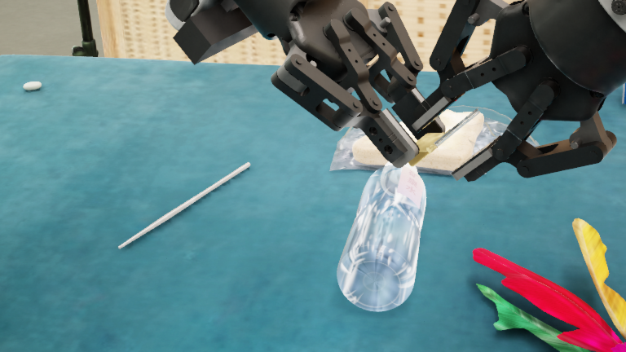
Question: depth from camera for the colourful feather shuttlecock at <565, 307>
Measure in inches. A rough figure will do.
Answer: 28

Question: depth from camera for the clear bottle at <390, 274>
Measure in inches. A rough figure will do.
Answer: 29

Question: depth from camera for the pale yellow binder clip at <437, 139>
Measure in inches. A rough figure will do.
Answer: 28

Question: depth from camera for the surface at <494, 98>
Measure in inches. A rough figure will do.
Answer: 43

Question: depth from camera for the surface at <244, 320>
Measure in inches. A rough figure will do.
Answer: 30

